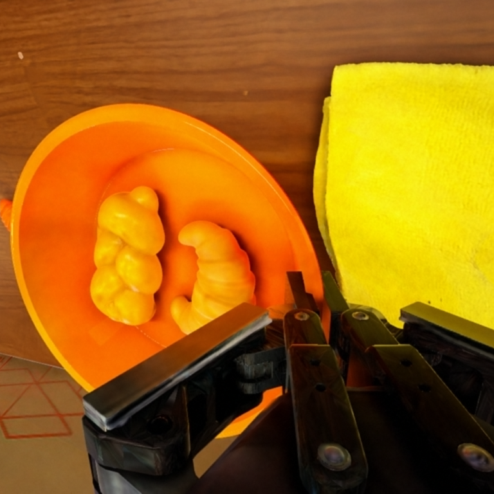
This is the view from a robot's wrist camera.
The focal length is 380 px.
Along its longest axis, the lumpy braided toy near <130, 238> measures 3 in.
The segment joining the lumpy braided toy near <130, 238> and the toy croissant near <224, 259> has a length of 2 in.
